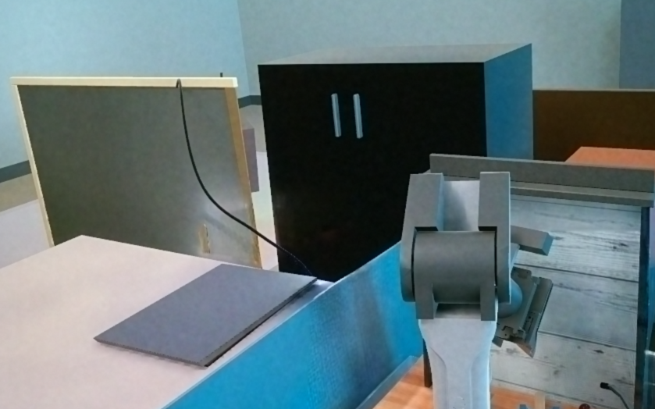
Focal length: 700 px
Input: Give the depth of the spot at pixel [414, 224] relative to the camera. Give it in inches.
Output: 23.7 inches or so.
Input: Give the depth of the laptop at [199, 318] relative to the camera. Give it in inches.
Output: 44.4 inches or so.
Input: Give the depth of the spot at pixel [633, 177] relative to the camera. Give it in inches.
Output: 36.4 inches or so.
Input: Give the depth of the dark red peg at [586, 408] relative to the camera. Give it in inches.
Output: 38.2 inches or so.
Input: Give the depth of the spot at pixel [486, 387] relative to the camera. Give it in inches.
Output: 23.7 inches or so.
Input: Give the depth of the spot at pixel [582, 218] relative to the camera. Give it in inches.
Output: 39.0 inches or so.
